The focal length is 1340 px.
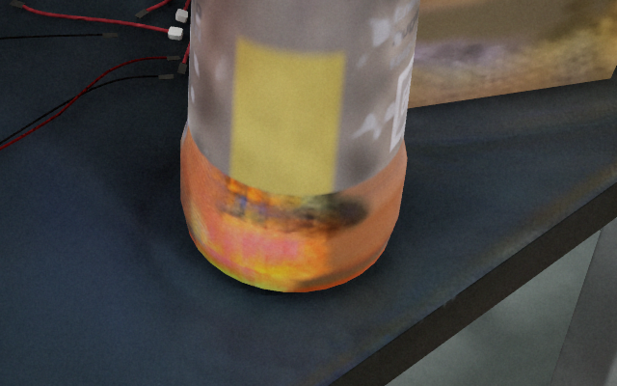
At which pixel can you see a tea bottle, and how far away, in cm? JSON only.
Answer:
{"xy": [254, 124], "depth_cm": 33.7}

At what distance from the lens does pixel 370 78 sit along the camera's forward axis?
1.083ft

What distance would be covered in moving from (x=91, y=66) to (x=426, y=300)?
0.14 metres

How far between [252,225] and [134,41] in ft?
0.42

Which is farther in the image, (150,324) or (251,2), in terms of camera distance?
(150,324)

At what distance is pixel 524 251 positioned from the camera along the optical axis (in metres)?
0.41

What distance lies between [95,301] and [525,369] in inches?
38.71

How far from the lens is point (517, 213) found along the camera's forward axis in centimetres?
41.7

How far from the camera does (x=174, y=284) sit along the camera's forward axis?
0.39 meters

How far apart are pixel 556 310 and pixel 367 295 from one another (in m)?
1.01

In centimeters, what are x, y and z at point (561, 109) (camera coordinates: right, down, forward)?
(8.6, -2.8, 45.4)

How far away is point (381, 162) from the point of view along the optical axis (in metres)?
0.36

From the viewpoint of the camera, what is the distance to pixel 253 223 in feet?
1.18

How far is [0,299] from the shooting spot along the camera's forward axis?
0.38 m

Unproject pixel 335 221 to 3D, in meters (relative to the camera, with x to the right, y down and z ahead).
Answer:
(0.007, 0.008, 0.360)

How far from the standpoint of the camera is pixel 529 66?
45.1 cm

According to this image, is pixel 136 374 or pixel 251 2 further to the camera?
pixel 136 374

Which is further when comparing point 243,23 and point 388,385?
point 388,385
